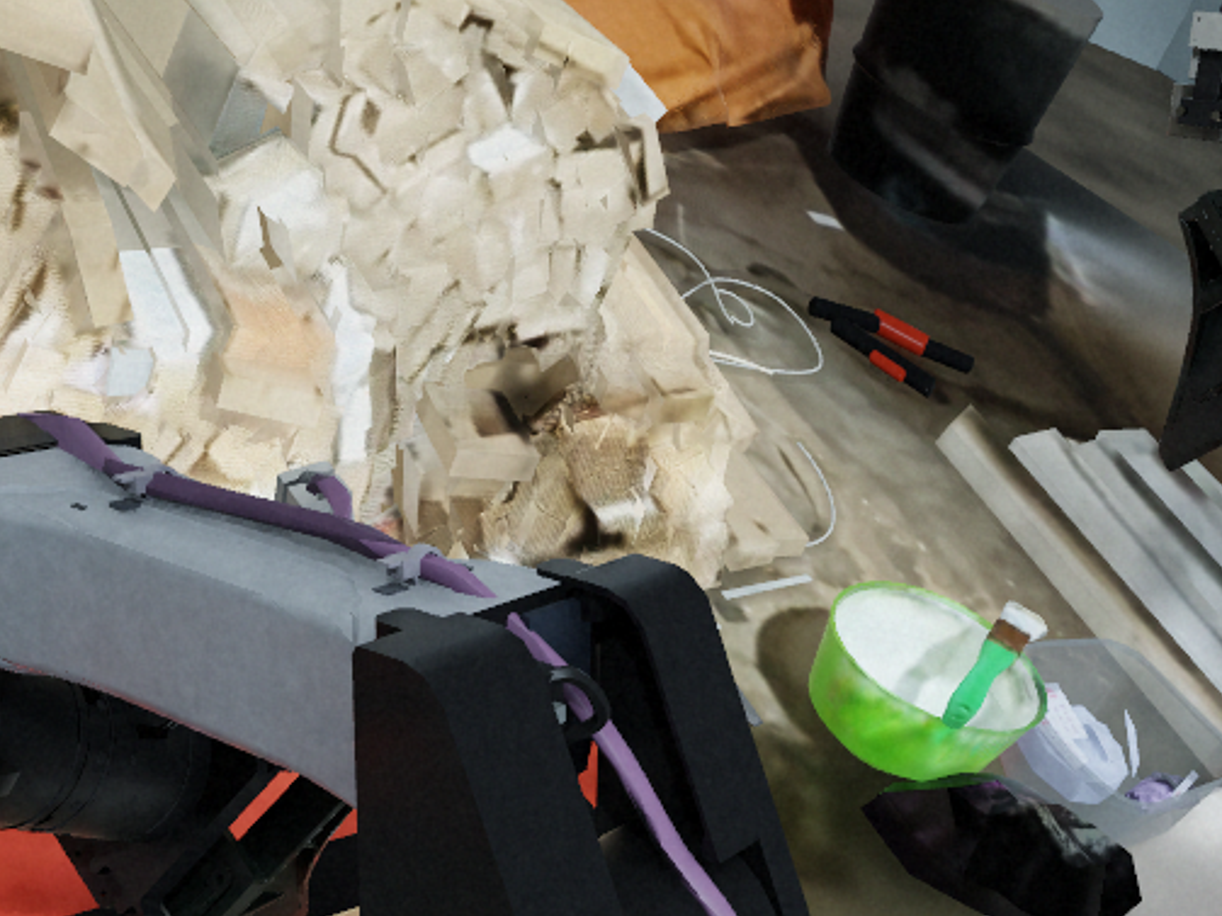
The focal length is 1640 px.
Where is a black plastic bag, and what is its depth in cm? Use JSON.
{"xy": [943, 829], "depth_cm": 90.5}
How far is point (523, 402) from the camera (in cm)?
93.9
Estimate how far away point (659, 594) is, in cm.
38.7
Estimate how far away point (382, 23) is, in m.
0.74
